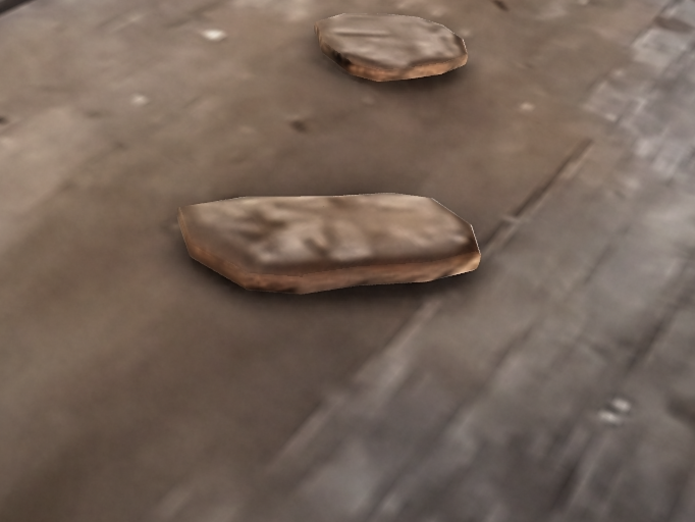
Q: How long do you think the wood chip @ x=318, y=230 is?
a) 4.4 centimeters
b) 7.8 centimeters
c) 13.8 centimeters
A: a) 4.4 centimeters
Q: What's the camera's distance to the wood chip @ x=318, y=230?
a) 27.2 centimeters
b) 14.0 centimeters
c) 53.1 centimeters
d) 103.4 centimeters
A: b) 14.0 centimeters
